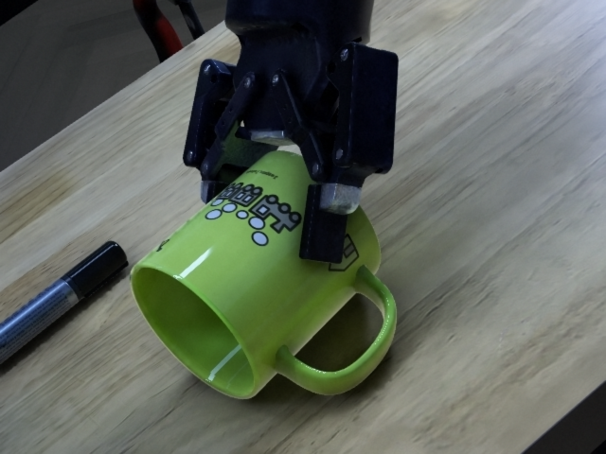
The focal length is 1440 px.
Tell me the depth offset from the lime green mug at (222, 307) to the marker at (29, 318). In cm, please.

15.3 cm

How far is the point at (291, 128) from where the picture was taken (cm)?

69.7 cm

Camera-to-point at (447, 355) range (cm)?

69.0 cm

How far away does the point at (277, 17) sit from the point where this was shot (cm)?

70.1 cm

